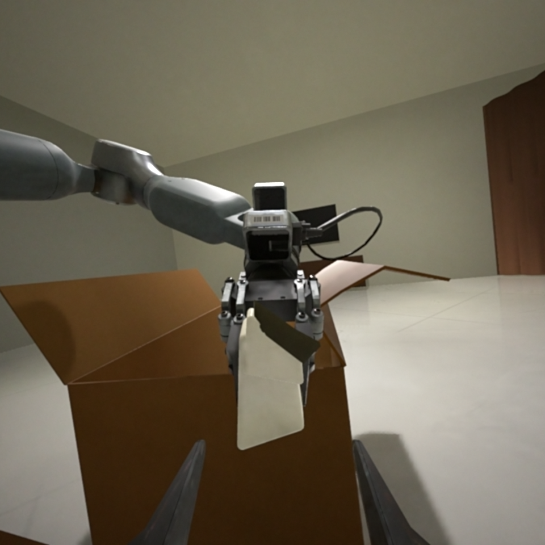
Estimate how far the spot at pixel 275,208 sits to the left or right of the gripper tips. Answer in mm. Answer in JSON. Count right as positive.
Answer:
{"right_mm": -5}
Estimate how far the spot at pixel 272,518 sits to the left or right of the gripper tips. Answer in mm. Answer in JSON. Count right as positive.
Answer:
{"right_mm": -10}
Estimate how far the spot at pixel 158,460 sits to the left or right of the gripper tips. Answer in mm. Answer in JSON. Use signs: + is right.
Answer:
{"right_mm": -179}
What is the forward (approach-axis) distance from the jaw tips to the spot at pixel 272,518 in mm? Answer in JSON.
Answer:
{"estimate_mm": 120}
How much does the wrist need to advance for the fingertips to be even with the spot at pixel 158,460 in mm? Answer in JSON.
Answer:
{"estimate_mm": 166}
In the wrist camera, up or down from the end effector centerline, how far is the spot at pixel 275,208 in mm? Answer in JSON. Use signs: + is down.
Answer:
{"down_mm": -41}
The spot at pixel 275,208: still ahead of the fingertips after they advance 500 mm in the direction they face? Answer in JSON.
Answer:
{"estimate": false}
